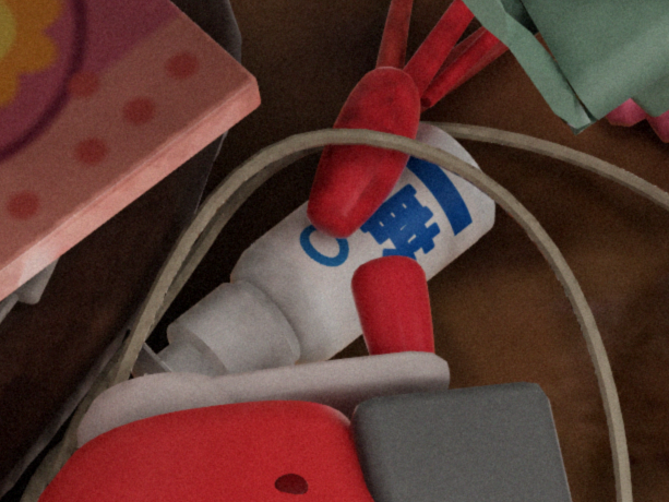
**Question:** Judging from the image, how far is the beige cord at (157, 299) from the spot at pixel (602, 220), in inches?
**Answer:** 3.8 in

**Question:** Which object has the greater depth, the spot at pixel (607, 228) or the spot at pixel (566, 90)?
**Answer:** the spot at pixel (607, 228)

**Question:** More than 10 in between the camera and the beige cord at (157, 299)?
**Answer:** yes

**Question:** Tell me which of the spot at pixel (602, 220) and the spot at pixel (136, 470) is more distant from the lens.
**Answer:** the spot at pixel (602, 220)

**Question:** what depth is the spot at pixel (264, 323) at
I need it in inches.
**Answer:** 22.7 in

